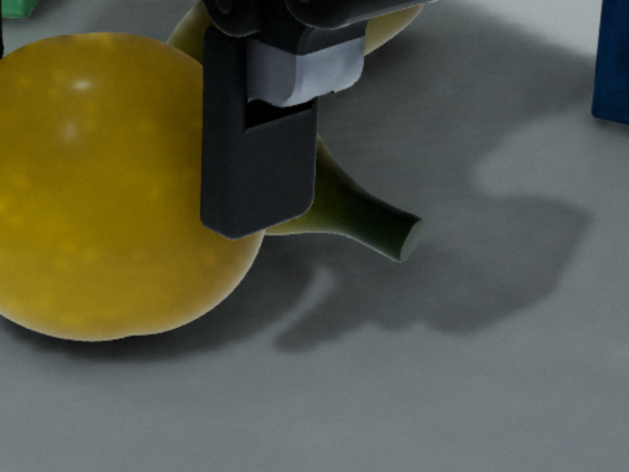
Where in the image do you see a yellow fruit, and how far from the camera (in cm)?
[53, 156], 29.9 cm

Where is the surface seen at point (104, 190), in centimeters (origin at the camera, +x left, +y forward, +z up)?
(3.6, 29.8, 0.8)

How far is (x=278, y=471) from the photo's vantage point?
290 millimetres

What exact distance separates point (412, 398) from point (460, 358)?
0.019m

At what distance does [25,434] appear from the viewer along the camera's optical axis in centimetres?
29.8

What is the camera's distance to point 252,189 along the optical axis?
0.952 ft

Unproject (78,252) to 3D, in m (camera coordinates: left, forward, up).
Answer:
(0.041, 0.300, -0.003)

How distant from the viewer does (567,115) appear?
449 mm

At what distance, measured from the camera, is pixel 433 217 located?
0.386 m

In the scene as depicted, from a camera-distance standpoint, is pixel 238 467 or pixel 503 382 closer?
pixel 238 467

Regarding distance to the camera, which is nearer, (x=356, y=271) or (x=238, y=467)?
(x=238, y=467)

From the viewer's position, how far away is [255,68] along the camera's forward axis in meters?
0.277

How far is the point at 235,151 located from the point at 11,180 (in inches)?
1.69

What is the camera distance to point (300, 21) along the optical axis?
0.259m

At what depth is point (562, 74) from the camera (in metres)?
0.477

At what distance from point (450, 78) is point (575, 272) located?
0.120 metres

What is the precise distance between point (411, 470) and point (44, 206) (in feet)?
0.256

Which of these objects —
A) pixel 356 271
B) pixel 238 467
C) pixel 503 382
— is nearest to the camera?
pixel 238 467
